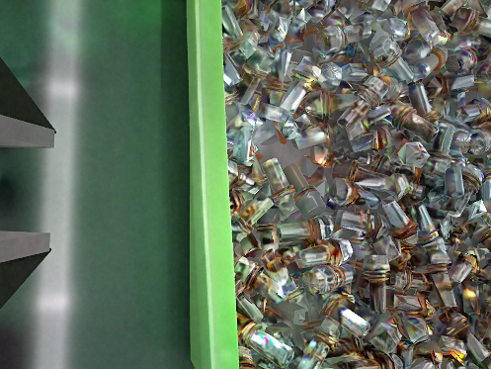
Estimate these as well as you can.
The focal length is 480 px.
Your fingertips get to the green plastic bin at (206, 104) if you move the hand 6 centimeters right, 4 centimeters up and 4 centimeters forward.
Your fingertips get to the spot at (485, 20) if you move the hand 21 centimeters right, 10 centimeters up and 15 centimeters forward.
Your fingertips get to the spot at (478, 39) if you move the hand 21 centimeters right, 10 centimeters up and 16 centimeters forward.
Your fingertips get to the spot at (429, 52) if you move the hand 17 centimeters right, 8 centimeters up and 13 centimeters forward.
